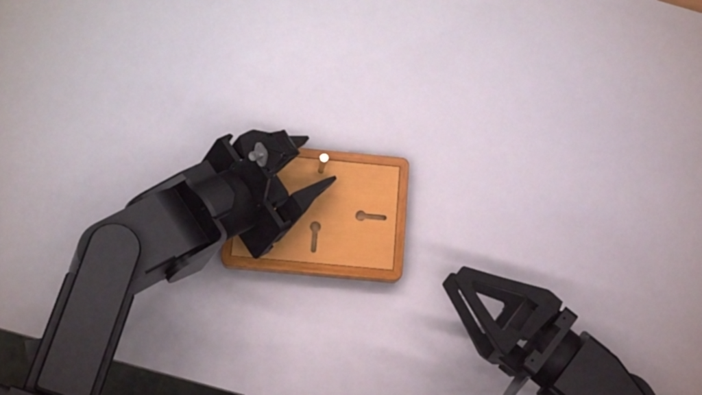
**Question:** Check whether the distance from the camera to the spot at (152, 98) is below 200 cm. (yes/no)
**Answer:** yes

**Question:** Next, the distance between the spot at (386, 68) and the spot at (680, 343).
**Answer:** 39.6 cm

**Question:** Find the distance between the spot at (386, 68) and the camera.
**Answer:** 117.6 cm

